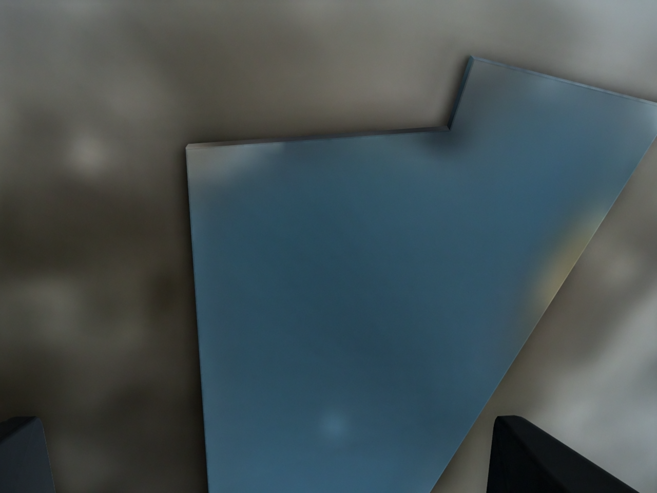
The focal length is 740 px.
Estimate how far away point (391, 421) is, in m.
0.089
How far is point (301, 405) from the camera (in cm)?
8.8
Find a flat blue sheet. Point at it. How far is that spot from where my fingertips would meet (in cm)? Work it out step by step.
Where the fingertips would meet: pixel (269, 462), depth ≈ 8.5 cm
Flat blue sheet: pixel (411, 319), depth ≈ 8.4 cm
Forward = object depth − fingertip depth = 8.4 − 8.5 = -0.1 cm
Right of the fingertips ≈ 1.6 cm
Down from the fingertips ≈ -1.6 cm
Distance = √(forward² + right² + down²) = √((-0.1)² + 1.6² + (-1.6)²) = 2.3 cm
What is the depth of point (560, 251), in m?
0.080
